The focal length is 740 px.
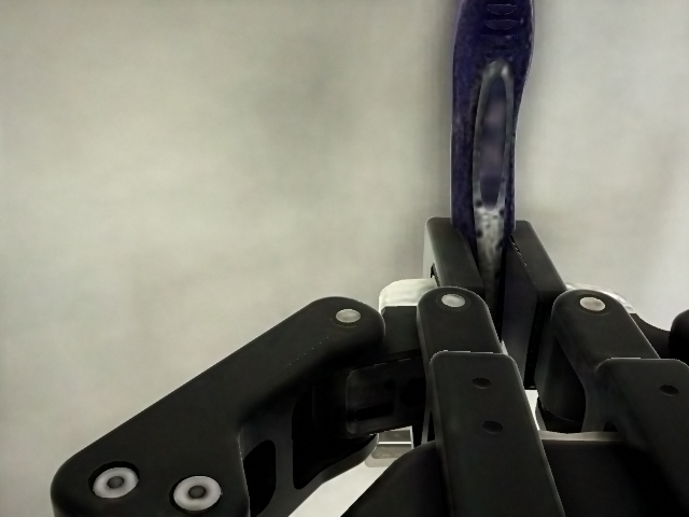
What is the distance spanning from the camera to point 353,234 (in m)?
0.191

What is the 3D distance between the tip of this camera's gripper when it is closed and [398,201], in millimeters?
28

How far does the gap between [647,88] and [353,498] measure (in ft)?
0.458

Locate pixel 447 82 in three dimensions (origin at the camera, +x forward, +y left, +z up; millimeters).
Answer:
(178, -25, 42)

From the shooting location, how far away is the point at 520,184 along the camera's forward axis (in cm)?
19.2

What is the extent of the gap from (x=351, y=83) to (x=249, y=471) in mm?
97

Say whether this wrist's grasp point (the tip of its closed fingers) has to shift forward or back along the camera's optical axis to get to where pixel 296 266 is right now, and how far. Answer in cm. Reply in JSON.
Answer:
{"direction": "forward", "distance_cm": 2.0}

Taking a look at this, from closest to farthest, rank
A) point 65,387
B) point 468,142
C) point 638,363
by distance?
point 638,363 < point 468,142 < point 65,387

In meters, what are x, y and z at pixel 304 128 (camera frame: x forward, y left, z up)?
(0.176, 0.010, 0.031)

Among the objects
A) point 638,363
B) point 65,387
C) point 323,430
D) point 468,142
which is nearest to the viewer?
point 638,363

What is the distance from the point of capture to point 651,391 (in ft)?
0.317

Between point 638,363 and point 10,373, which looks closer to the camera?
point 638,363

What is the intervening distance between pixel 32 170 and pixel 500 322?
0.105m

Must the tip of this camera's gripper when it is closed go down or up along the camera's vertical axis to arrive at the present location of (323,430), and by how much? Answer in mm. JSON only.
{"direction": "down", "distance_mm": 30}

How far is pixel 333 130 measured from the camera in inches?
7.01

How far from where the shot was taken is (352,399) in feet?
0.396

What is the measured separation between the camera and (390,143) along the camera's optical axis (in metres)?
0.183

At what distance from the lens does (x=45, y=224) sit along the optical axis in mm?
162

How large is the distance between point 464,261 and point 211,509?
79 mm

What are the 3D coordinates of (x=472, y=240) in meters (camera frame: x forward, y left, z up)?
(0.157, -0.027, 0.004)

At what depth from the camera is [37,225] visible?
0.161 meters

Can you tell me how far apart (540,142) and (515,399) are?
108 millimetres

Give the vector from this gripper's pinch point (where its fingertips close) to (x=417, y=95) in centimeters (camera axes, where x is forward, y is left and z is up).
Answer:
(0.7, 1.3, 3.9)

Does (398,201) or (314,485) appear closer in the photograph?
(314,485)

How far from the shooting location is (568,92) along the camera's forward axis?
0.182m

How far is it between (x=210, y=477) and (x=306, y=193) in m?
0.105

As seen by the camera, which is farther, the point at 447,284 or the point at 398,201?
the point at 398,201
